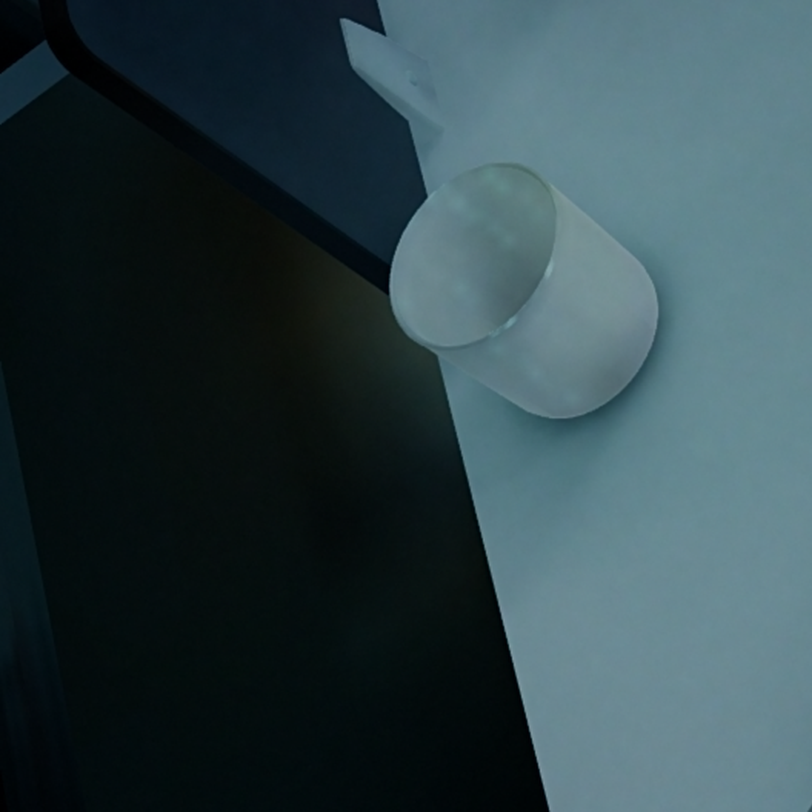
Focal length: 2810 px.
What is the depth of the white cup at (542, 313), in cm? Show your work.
Actual span ≈ 10.7 cm
Opposite edges: (420, 207), (624, 385)
Apparent span = √((624 - 420)² + (385 - 207)²) = 271 px
Depth = focal length · actual span / apparent span = 2810 · 10.7 / 271 = 110.9 cm
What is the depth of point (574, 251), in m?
1.070
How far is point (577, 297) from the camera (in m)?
1.073
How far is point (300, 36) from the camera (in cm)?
116.7
